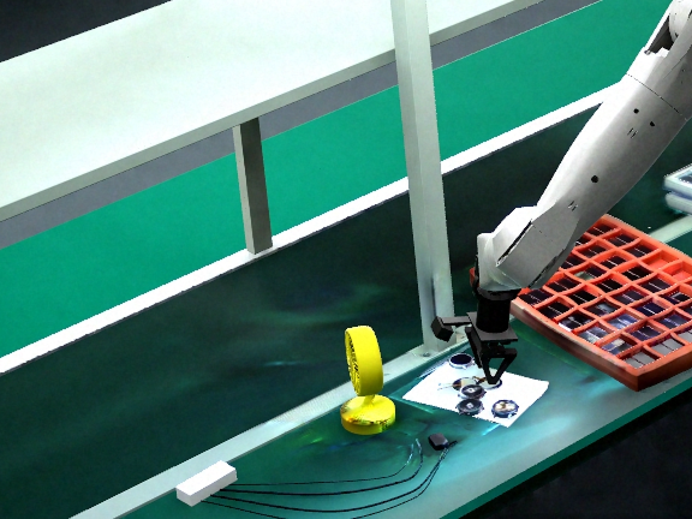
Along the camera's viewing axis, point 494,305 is 3.7m out.
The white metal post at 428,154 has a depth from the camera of 3.7m.
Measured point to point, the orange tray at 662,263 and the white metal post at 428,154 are 0.6m apart.
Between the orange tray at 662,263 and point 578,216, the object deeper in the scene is the orange tray at 662,263.
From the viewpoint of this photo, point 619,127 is 3.1m away.
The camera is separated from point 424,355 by 3.9m.
